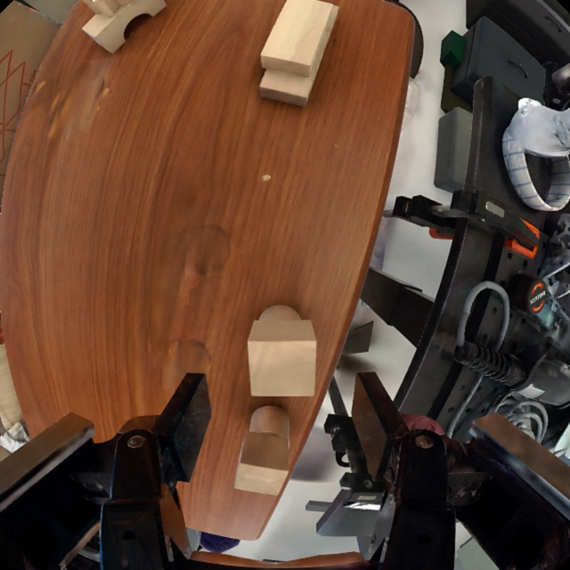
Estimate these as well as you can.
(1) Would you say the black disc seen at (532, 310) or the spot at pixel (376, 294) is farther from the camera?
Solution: the spot at pixel (376, 294)
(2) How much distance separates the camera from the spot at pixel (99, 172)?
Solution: approx. 6.0in
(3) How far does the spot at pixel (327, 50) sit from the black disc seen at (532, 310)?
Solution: approx. 10.0in
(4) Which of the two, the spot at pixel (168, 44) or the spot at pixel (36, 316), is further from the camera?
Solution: the spot at pixel (36, 316)
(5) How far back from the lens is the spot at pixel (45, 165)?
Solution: approx. 5.8in
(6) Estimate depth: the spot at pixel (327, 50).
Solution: approx. 5.4in
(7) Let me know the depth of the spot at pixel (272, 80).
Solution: approx. 5.1in
